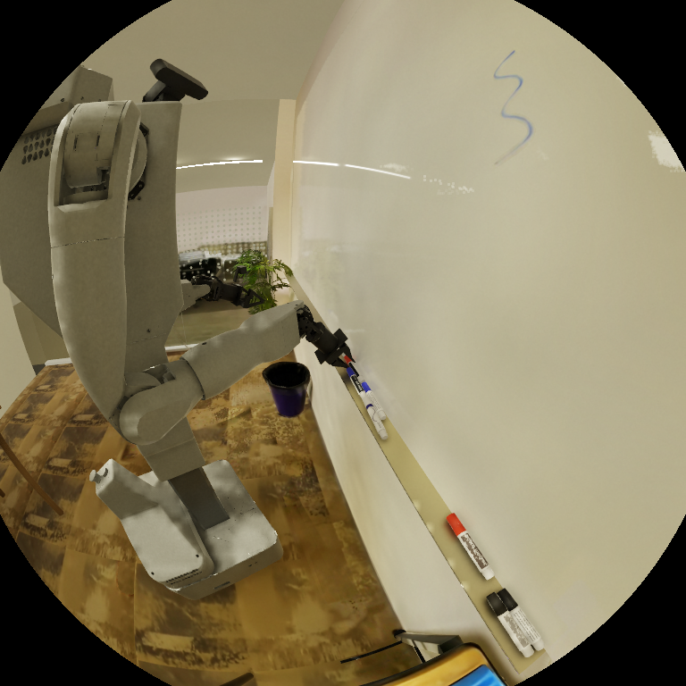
how much farther is the purple black container located at x=296, y=375 compared to the red-capped marker located at x=469, y=544
Use centimeters. Roughly is fine.
153 cm

i need the depth for pixel x=534, y=540
Use centimeters. Roughly is fine.
20 cm

closer one? pixel x=303, y=234 / the potted plant located at x=266, y=294
pixel x=303, y=234

How far back from the lens is pixel x=510, y=589? Use centimeters. Roughly is fine.
21 cm

